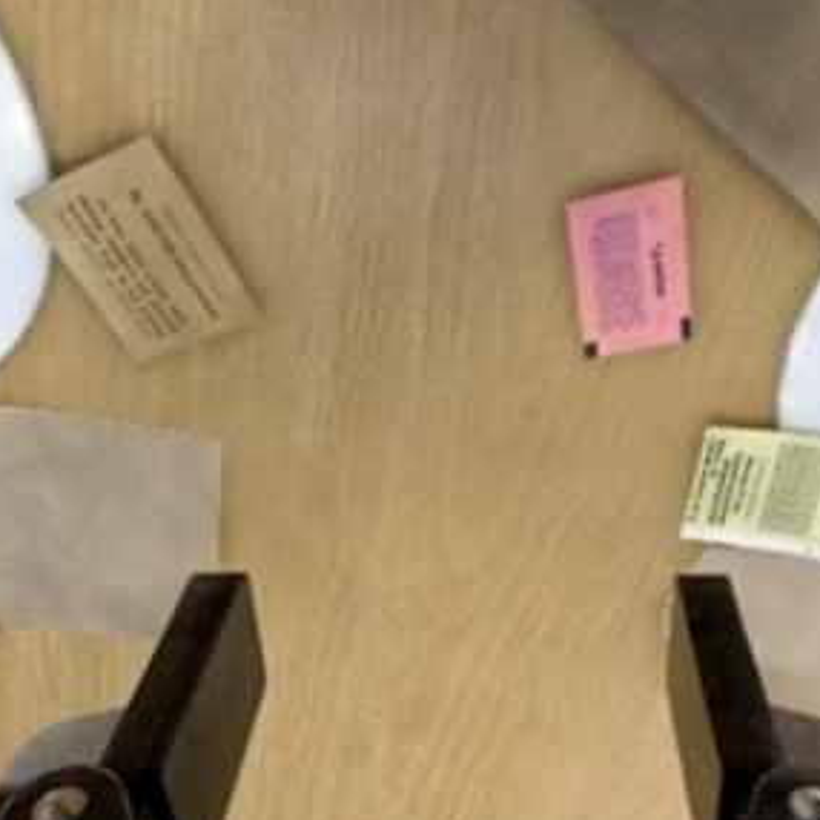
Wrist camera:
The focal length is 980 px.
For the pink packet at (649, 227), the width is 3 centimetres.
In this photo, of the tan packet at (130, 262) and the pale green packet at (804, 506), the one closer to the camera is the tan packet.
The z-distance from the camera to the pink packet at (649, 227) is 29 centimetres.
